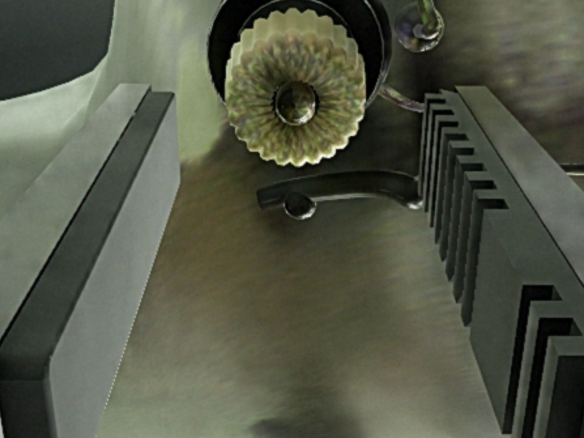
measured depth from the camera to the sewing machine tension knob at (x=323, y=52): 9.6cm
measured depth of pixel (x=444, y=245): 8.1cm
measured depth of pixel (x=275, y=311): 13.7cm
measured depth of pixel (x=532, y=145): 7.7cm
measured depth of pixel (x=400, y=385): 14.3cm
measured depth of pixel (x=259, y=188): 13.1cm
